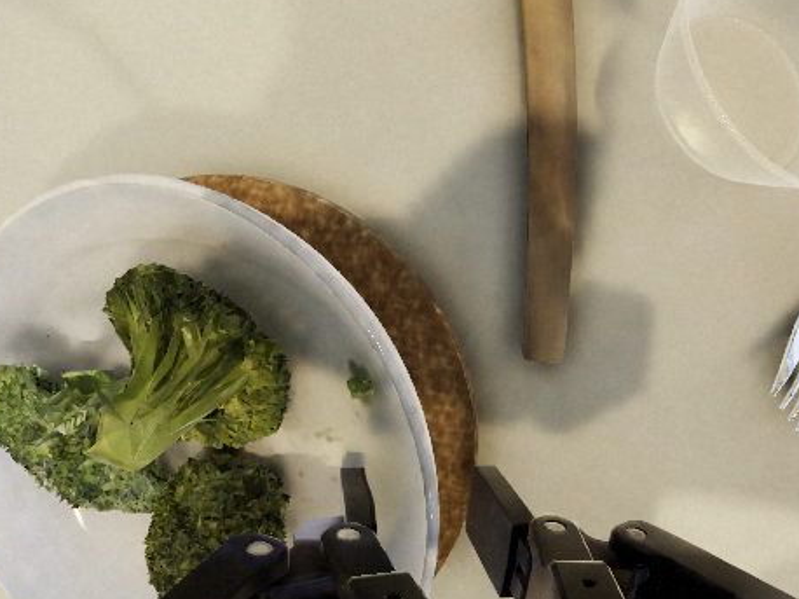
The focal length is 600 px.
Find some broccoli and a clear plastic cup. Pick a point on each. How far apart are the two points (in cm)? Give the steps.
Broccoli: pixel (175, 386), depth ≈ 16.3 cm
Clear plastic cup: pixel (752, 60), depth ≈ 13.4 cm
Gap across the image ≈ 20.2 cm
Depth gap = 16.3 - 13.4 = 2.9 cm
Straight-line distance = √(gap across the image² + depth gap²) = √(20.2² + 2.9²) = 20.4 cm
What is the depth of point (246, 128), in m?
0.196
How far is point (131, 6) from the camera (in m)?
0.198
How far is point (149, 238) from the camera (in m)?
0.183
